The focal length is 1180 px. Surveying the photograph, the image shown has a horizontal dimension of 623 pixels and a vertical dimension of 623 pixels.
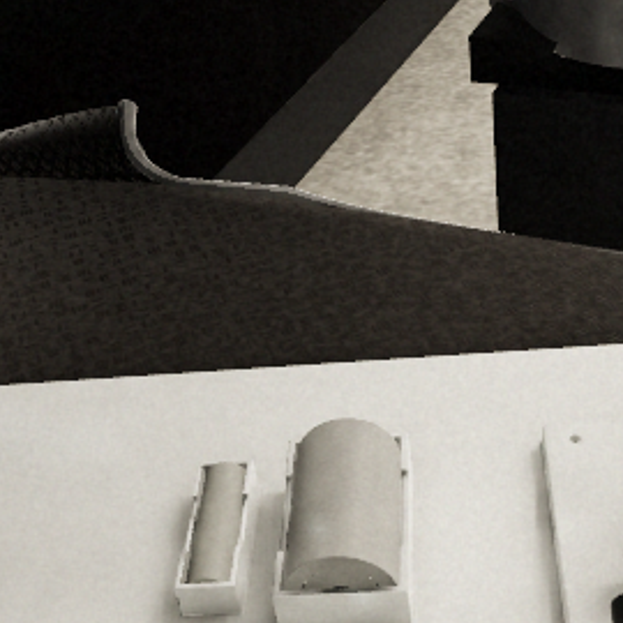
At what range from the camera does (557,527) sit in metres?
0.35

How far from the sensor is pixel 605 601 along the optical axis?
329 mm

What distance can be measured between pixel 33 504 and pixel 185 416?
0.207ft

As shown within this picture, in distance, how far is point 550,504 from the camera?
0.37 m

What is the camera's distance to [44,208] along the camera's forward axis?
0.58 meters

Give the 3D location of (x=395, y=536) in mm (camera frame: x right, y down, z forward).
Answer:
(24, 66, 340)

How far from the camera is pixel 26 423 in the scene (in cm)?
44.0

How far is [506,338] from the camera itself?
45.4 cm

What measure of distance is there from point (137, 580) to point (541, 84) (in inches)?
14.24

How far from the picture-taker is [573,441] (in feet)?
1.27

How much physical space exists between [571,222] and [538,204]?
20mm

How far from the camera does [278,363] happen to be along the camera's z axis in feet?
1.51

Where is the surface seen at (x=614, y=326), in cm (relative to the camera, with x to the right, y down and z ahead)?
(11.6, 0.6, 45.1)

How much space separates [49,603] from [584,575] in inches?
6.49

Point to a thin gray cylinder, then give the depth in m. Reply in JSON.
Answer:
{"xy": [215, 543], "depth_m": 0.358}

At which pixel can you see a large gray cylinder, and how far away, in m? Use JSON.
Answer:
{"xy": [328, 511], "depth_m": 0.336}
